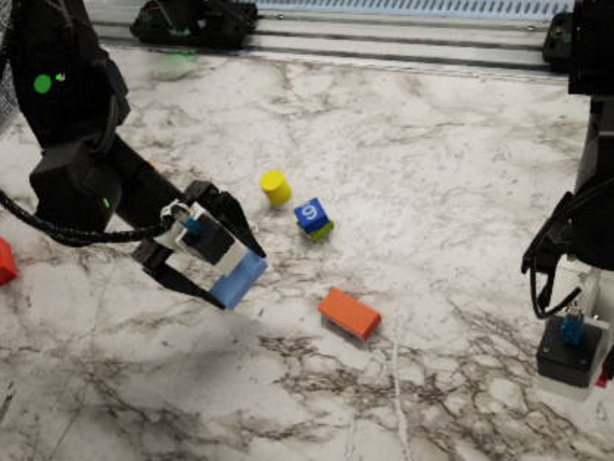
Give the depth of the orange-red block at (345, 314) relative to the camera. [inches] 28.9
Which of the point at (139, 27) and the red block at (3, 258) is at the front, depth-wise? red block at (3, 258)
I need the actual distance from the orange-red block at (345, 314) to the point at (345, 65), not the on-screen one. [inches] 14.5
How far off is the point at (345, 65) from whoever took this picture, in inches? 37.4
